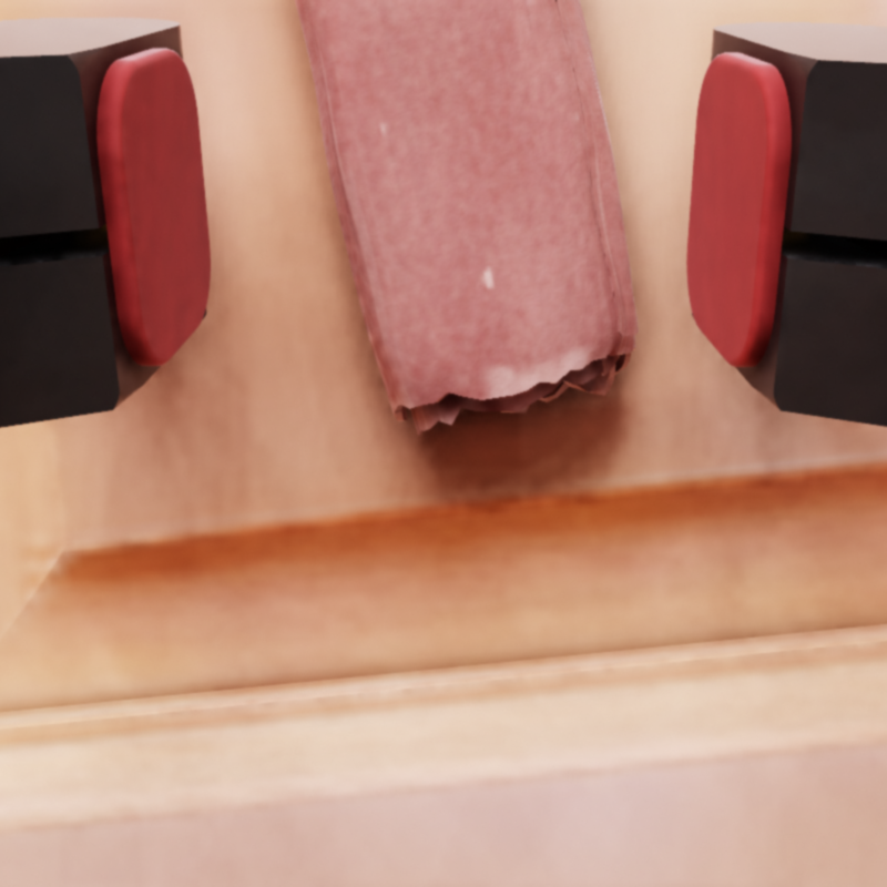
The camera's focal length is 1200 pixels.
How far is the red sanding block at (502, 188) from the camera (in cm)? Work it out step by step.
Actual size ≈ 3.9 cm
Edge pixels: (339, 221), (615, 166)
Size in pixels = √((615 - 339)² + (221 - 166)²) = 281 px
Depth = focal length · actual size / size in pixels = 1200 · 3.9 / 281 = 16.7 cm
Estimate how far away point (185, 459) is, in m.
0.183
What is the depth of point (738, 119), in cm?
13.5
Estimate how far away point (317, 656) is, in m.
0.191
